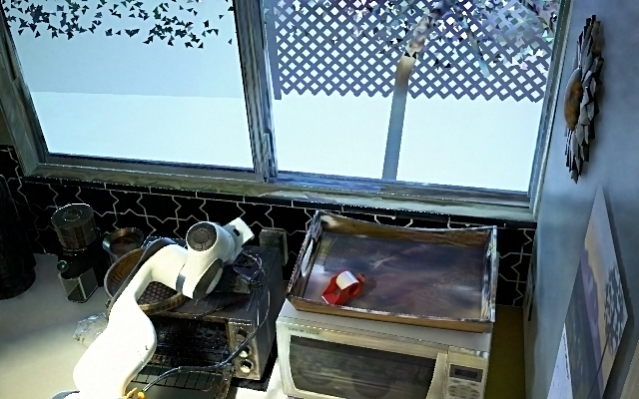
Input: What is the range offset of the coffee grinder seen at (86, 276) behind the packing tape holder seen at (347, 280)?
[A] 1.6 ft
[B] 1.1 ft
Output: A
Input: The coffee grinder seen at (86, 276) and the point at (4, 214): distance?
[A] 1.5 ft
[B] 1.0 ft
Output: B
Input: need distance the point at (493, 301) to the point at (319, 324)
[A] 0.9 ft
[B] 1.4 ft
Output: B
